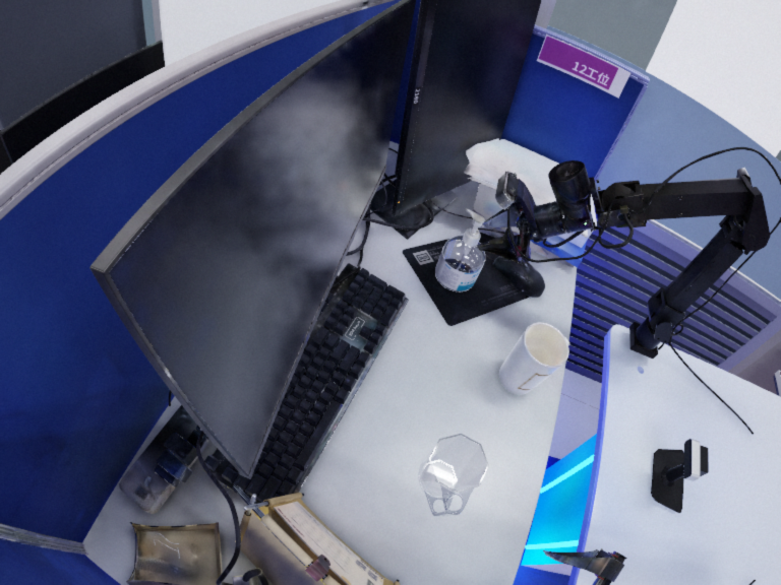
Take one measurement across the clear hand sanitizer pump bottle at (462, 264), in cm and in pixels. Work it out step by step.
Physical span ≈ 8.3 cm
Edge pixels: (440, 254), (479, 273)
Span in the image = √((479 - 440)² + (273 - 254)²) = 43 px
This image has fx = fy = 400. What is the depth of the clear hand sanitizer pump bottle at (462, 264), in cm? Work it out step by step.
Depth = focal length × physical span / span in the image = 400 × 8.3 / 43 = 77.2 cm
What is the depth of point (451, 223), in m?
0.925
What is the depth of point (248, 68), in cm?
41.9
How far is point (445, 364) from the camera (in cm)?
69.3
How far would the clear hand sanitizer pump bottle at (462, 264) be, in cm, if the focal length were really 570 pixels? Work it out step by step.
Depth = focal length × physical span / span in the image = 570 × 8.3 / 43 = 110.0 cm
